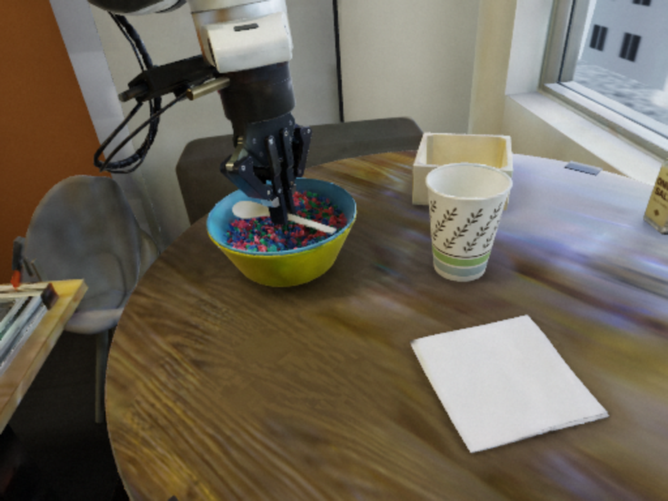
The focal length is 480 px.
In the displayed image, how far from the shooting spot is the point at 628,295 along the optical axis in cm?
50.5

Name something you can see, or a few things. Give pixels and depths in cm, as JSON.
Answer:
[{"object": "white patterned paper cup", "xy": [466, 185], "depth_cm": 54.7}, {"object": "white spoon", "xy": [253, 212], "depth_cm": 59.2}, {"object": "white paper napkin", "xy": [467, 369], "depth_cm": 43.0}, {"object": "yellow bowl", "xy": [291, 264], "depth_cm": 50.3}]

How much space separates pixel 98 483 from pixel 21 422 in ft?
1.496

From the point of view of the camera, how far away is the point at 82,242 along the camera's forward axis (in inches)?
59.74

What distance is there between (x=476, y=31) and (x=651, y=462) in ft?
6.510

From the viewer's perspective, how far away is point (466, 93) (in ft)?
6.963

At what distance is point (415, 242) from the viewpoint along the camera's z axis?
24.21 inches

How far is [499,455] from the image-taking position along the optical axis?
36.4 cm

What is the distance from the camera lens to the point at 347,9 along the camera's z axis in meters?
1.885

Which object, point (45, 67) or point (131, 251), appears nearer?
point (131, 251)

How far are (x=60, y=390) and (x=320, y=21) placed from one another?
69.10 inches

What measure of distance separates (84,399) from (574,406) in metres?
1.839

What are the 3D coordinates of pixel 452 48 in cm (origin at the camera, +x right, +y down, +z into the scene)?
(50.0, -85.3, 201.1)

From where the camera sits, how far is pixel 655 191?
596 millimetres

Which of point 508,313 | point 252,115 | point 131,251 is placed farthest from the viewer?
point 131,251

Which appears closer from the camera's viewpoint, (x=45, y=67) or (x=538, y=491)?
(x=538, y=491)

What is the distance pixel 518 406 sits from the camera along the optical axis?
1.294 ft

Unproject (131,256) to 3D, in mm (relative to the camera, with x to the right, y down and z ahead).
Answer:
(-660, 19, 1546)
